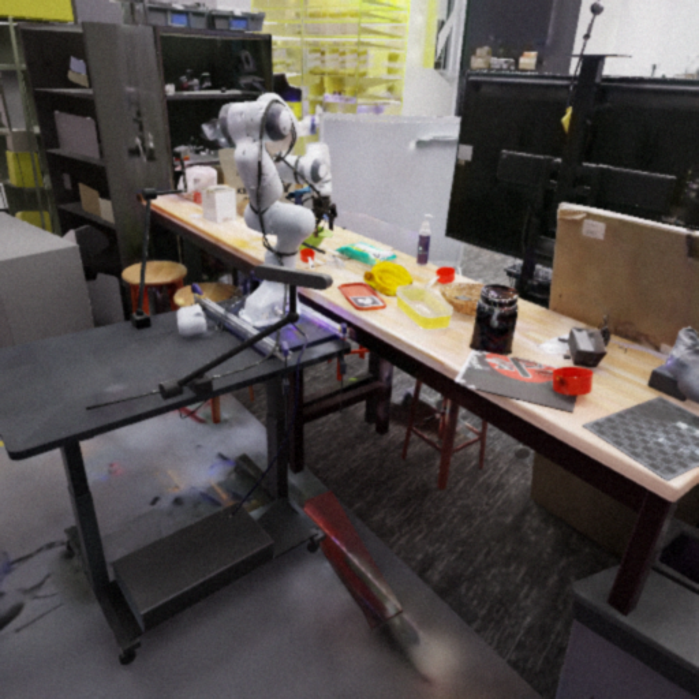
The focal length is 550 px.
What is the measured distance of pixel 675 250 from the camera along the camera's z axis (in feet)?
4.964

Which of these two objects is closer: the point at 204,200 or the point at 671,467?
the point at 671,467

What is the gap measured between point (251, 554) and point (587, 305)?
4.642 feet

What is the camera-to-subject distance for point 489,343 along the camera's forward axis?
1.606 meters

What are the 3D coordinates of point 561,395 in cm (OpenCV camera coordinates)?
(54.3, 11.7, 141.3)

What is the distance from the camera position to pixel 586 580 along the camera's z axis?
4.570 ft

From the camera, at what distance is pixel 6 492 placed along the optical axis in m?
2.403

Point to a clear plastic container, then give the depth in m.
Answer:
[436,317], 1.707 m

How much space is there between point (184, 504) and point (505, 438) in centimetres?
162.2

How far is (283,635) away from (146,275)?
1925mm

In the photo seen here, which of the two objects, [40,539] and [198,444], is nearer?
[40,539]

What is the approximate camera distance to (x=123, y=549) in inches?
84.85

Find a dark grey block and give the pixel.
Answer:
[580,351]

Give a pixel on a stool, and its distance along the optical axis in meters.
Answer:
(447,437), 2.419 meters

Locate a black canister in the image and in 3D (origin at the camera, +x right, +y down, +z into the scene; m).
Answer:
(492, 340), at (0.413, -0.026, 1.600)

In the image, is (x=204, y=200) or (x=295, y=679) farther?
(x=204, y=200)

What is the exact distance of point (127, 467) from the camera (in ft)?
8.445

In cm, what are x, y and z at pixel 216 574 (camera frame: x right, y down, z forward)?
(-44.3, 74.8, 184.0)

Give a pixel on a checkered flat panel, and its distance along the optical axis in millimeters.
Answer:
[676,438], 1263 millimeters

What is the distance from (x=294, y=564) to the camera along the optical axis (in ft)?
6.970

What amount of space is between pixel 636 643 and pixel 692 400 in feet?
1.950

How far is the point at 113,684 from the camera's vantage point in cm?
169.9
